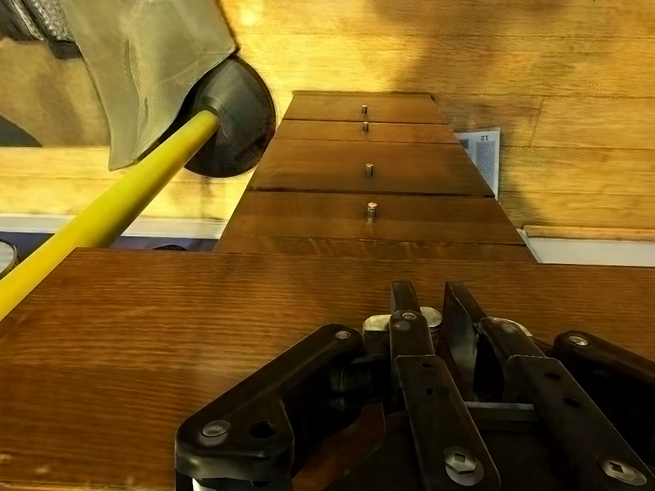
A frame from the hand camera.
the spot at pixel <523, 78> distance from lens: 106.4 cm
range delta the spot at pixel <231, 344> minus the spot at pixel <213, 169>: -104.4 cm
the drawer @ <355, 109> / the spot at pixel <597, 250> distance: 85.5 cm
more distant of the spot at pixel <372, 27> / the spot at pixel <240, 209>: the spot at pixel <372, 27>
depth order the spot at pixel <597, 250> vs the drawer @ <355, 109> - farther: the spot at pixel <597, 250>
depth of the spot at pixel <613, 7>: 97.4 cm
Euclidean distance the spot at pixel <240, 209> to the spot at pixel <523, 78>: 89.5 cm
